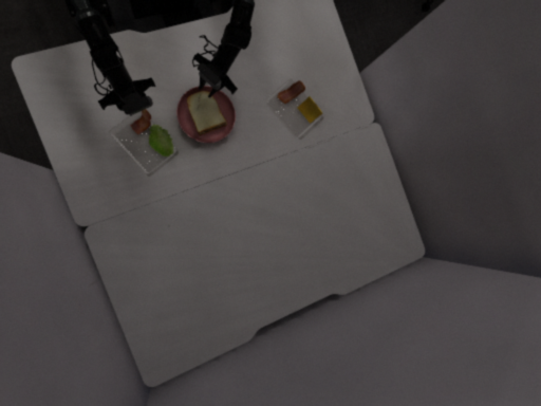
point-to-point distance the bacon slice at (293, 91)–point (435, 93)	50.2 cm
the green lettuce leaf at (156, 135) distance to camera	119.5 cm
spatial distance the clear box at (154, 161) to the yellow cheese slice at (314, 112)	62.2 cm
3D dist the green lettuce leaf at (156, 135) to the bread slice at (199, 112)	16.8 cm
